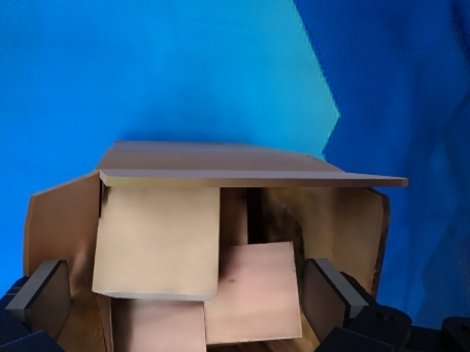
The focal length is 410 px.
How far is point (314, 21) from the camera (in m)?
0.297
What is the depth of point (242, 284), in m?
0.207
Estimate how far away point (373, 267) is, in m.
0.163
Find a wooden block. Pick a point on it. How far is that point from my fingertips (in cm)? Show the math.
Where the fingertips would meet: pixel (187, 276), depth ~ 15.4 cm
Wooden block: pixel (264, 302), depth ~ 20.6 cm
Forward = object depth - fingertip depth = 20.6 - 15.4 = 5.2 cm
Right of the fingertips ~ 3.8 cm
Down from the fingertips ~ 2.0 cm
Straight-line distance = sqrt(forward**2 + right**2 + down**2) = sqrt(5.2**2 + 3.8**2 + 2.0**2) = 6.7 cm
